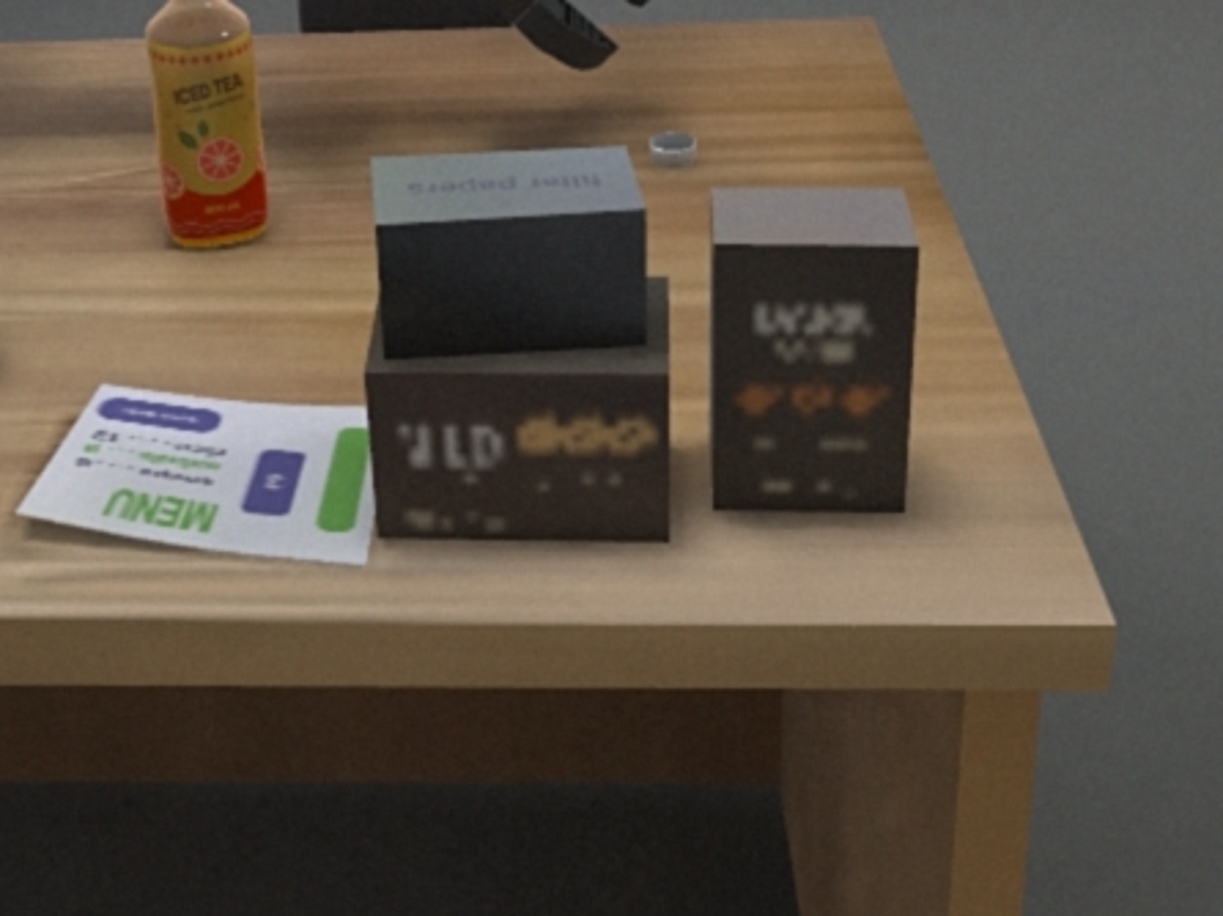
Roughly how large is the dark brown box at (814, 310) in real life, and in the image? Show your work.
Actual span ≈ 16.7 cm
Edges: (814, 187), (814, 512)
Span in pixels = 512 - 187 = 325 px
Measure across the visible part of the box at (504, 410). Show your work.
Actual span ≈ 14.8 cm
Edges: (368, 410), (669, 410)
Span in pixels = 669 - 368 = 301 px
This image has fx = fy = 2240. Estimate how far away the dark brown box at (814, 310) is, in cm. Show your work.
Distance = focal length × actual span / span in pixels = 2240 × 16.7 / 325 = 115.1 cm
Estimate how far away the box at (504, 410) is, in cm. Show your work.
Distance = focal length × actual span / span in pixels = 2240 × 14.8 / 301 = 110.1 cm
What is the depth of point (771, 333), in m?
1.10
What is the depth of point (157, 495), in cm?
119.0
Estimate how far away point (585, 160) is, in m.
1.14
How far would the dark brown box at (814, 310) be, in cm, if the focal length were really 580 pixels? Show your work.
Distance = focal length × actual span / span in pixels = 580 × 16.7 / 325 = 29.8 cm
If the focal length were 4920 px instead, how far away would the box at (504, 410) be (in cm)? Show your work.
Distance = focal length × actual span / span in pixels = 4920 × 14.8 / 301 = 241.9 cm
